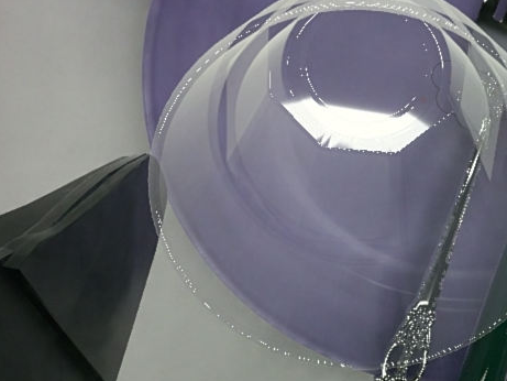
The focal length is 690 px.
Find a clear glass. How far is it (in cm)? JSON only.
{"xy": [352, 149], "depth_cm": 22.0}
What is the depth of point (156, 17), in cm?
19.1
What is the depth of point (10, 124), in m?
0.24
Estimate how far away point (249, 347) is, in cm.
27.0
